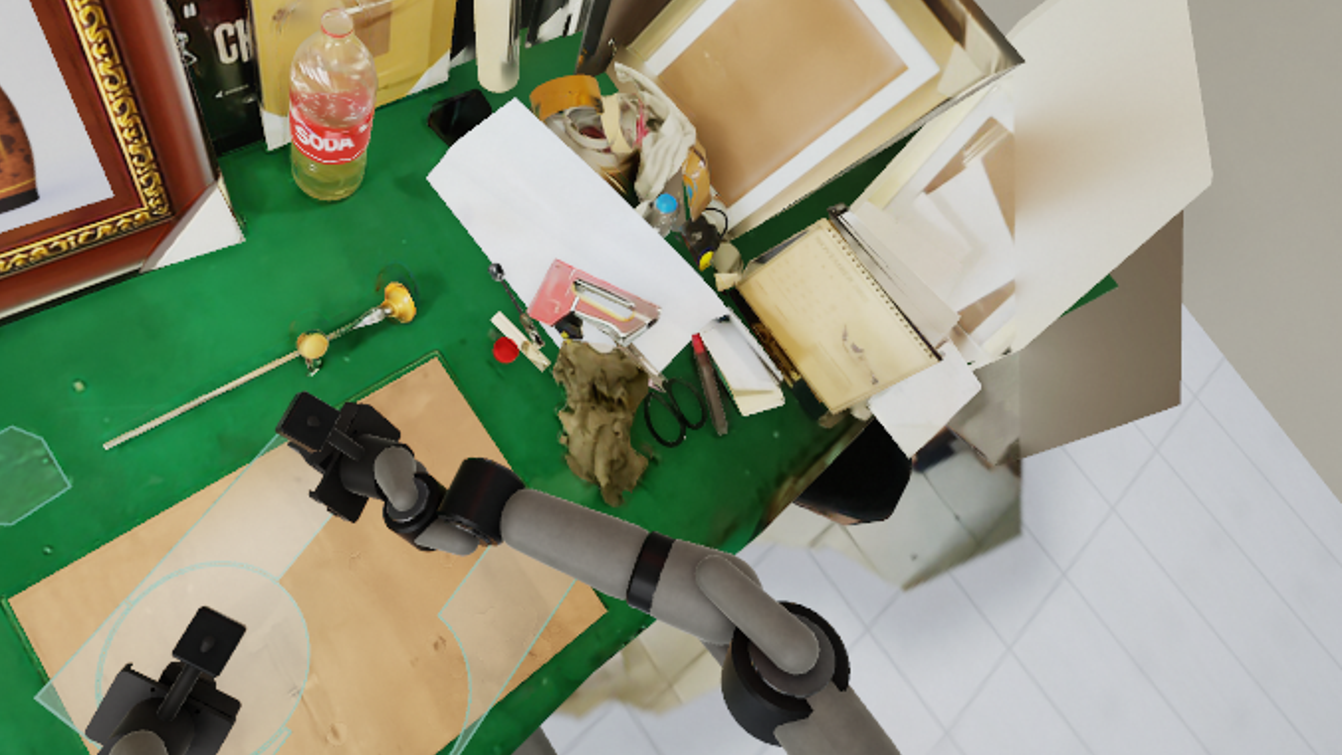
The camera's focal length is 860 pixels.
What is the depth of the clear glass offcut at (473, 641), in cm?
89.8
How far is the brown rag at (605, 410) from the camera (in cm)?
105.2
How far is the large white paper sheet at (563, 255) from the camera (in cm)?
106.0
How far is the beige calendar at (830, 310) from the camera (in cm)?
102.2
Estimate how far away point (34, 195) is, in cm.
79.2
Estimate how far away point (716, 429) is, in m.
1.059
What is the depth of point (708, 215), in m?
1.158
